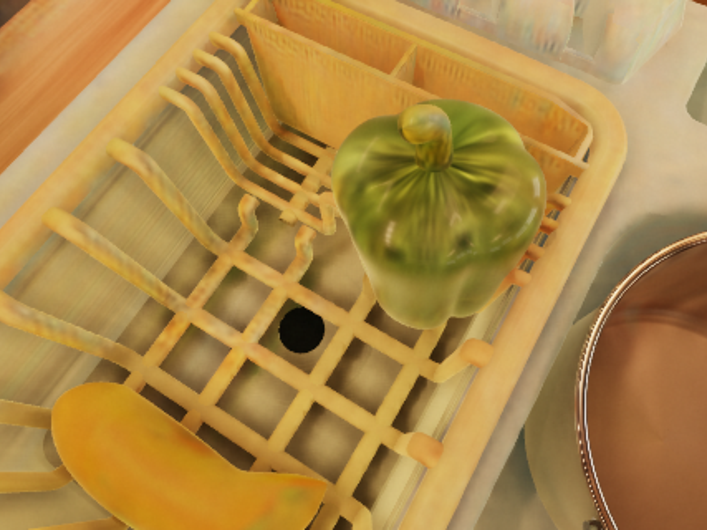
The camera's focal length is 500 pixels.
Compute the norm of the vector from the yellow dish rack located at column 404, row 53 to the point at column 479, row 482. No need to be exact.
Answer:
roughly 12 centimeters
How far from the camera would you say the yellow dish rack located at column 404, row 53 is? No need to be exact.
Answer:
roughly 15 centimeters
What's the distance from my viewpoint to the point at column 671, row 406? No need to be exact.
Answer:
roughly 16 centimeters
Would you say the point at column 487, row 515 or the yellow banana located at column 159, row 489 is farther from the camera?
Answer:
the point at column 487, row 515
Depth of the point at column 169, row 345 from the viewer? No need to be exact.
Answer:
roughly 17 centimeters
